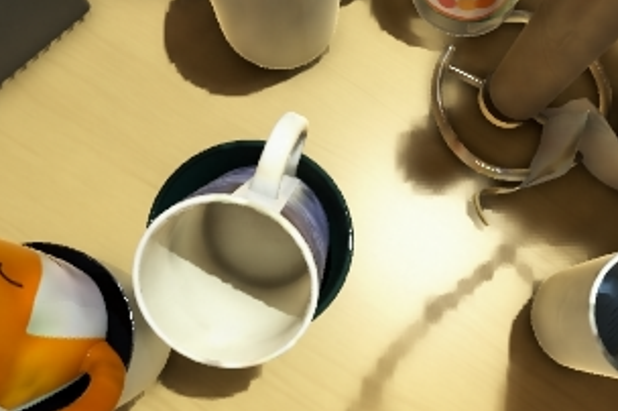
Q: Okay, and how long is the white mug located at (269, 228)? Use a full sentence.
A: The longest visible dimension of the white mug located at (269, 228) is 9.9 cm.
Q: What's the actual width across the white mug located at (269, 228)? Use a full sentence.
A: A grasp on the white mug located at (269, 228) requires a jaw opening of about 7.1 cm.
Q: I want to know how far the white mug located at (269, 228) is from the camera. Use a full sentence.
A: The range from the camera to the white mug located at (269, 228) is 29.5 cm.
